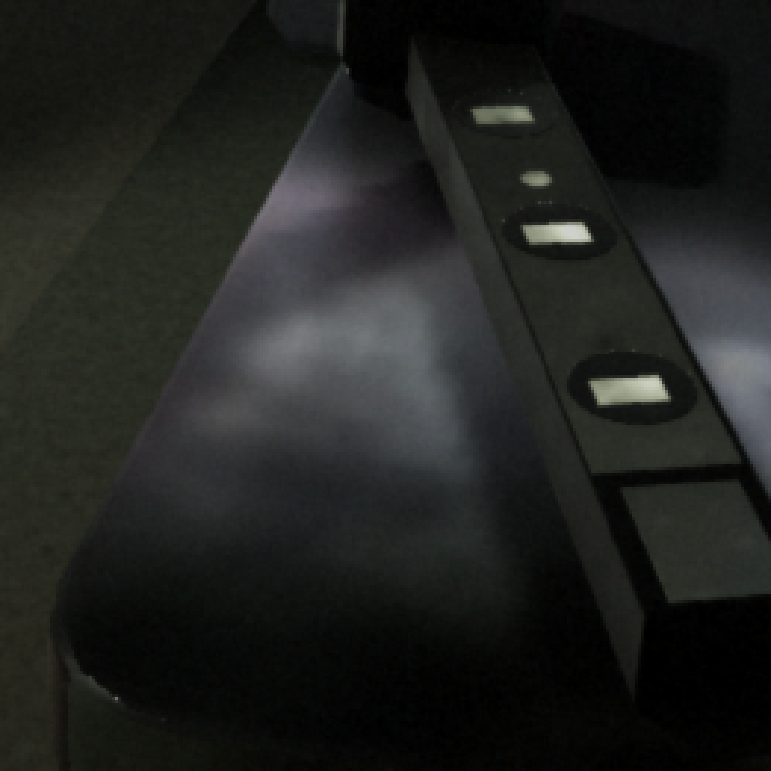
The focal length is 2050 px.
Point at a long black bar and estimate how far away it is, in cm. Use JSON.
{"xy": [748, 618], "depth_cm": 29.1}
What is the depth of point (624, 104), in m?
0.475
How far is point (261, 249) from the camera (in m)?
0.401
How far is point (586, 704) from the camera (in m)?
0.294
